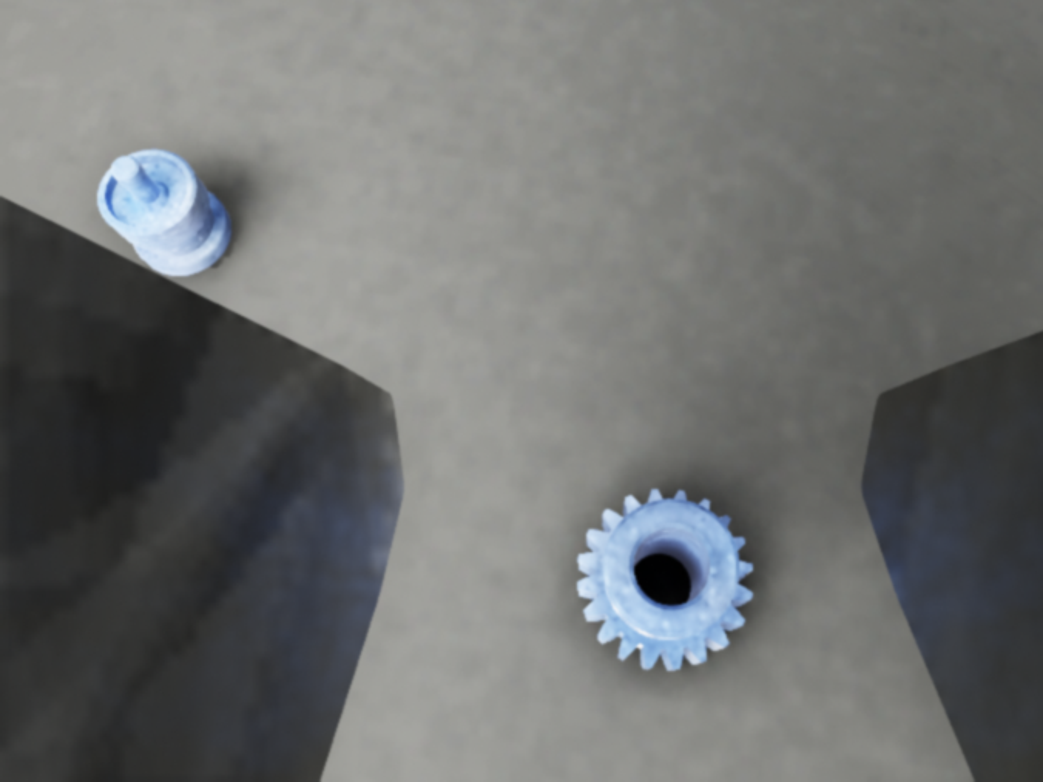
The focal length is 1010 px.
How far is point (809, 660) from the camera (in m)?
0.133
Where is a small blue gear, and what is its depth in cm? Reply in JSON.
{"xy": [627, 600], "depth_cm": 11.6}
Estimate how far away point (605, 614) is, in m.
0.126
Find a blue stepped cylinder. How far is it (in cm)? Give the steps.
Pixel: (178, 208)
Edges: (131, 243), (198, 178)
Size in pixels = √((198 - 131)² + (243 - 178)²) = 93 px
Physical size ≈ 1.3 cm
Distance from the camera = focal length · physical size / size in pixels = 1010 · 1.3 / 93 = 14.1 cm
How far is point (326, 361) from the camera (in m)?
0.070
